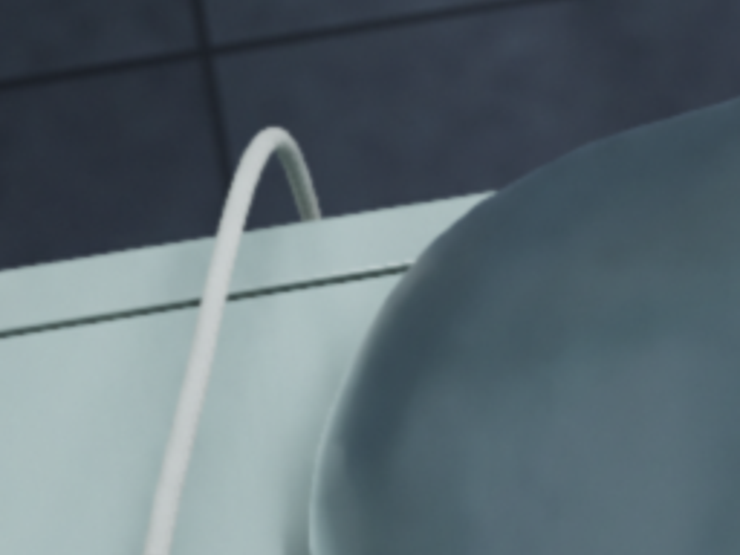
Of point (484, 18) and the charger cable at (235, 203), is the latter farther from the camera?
No
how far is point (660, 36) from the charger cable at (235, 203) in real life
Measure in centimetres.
Around 90.9 cm.
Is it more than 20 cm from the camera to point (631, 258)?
Yes
